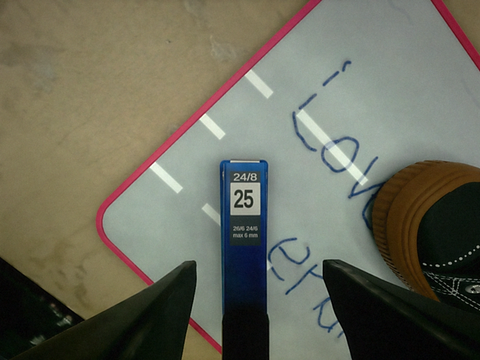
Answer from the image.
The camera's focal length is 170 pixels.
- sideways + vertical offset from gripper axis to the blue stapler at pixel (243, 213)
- 0.008 meters left, then 0.035 meters up.
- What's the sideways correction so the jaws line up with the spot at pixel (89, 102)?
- 0.125 meters left.
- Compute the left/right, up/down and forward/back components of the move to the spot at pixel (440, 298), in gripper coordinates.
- 0.122 meters right, then 0.021 meters down, then 0.037 meters forward.
